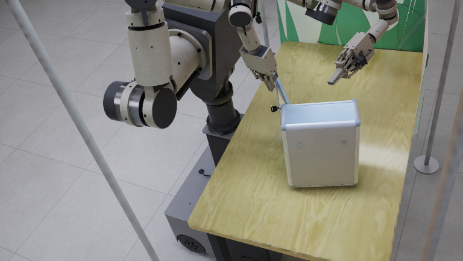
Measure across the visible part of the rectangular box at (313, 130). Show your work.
Actual size ≈ 21.1 cm
Opposite edges: (281, 132), (360, 129)
Size in pixels = √((360 − 281)² + (132 − 129)²) = 79 px
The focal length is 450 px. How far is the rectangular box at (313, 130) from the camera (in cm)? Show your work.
Distance = focal length × actual size / size in pixels = 450 × 21.1 / 79 = 120.2 cm
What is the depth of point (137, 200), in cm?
249.8
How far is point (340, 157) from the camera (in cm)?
130.7
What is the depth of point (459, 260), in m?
1.95
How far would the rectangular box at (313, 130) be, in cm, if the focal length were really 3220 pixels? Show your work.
Distance = focal length × actual size / size in pixels = 3220 × 21.1 / 79 = 860.0 cm
